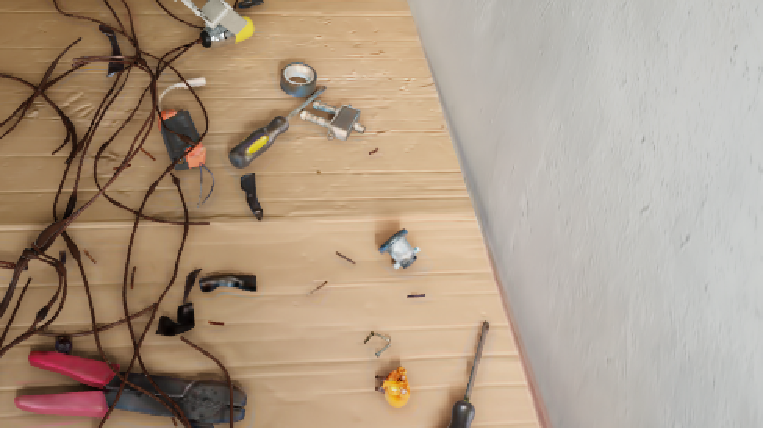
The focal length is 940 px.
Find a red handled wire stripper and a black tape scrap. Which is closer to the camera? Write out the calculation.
Red handled wire stripper: at (46, 402), depth ≈ 76.8 cm
Black tape scrap: at (250, 286), depth ≈ 87.8 cm
Compare the depths: 76.8 < 87.8
Closer: red handled wire stripper
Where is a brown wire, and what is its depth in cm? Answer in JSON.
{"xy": [69, 208], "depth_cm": 91.3}
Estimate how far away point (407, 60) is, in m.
1.14
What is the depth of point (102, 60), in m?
1.07
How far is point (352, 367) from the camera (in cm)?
83.2
